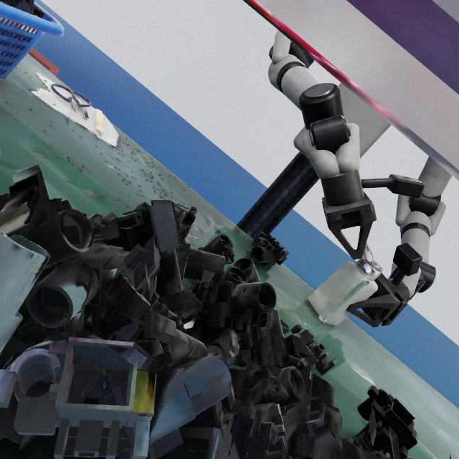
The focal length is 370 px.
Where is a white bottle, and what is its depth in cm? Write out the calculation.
Location: (333, 289)
Opposite edges: (317, 316), (362, 274)
Size in pixels = √((362 − 317)² + (316 − 274)²) = 62 px
Physical size ≈ 10.5 cm
Distance = focal length × physical size ÷ size in pixels = 370 × 10.5 ÷ 62 = 62.7 cm
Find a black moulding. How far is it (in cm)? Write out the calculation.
Location: (236, 303)
Opposite edges: (200, 308), (275, 306)
Size in pixels = √((275 − 200)² + (308 − 306)²) = 75 px
Physical size ≈ 6.8 cm
Distance = focal length × physical size ÷ size in pixels = 370 × 6.8 ÷ 75 = 33.5 cm
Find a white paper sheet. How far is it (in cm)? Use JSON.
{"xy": [111, 132], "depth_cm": 69.2}
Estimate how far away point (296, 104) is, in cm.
66.2
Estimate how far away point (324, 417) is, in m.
0.26
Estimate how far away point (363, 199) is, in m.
0.56
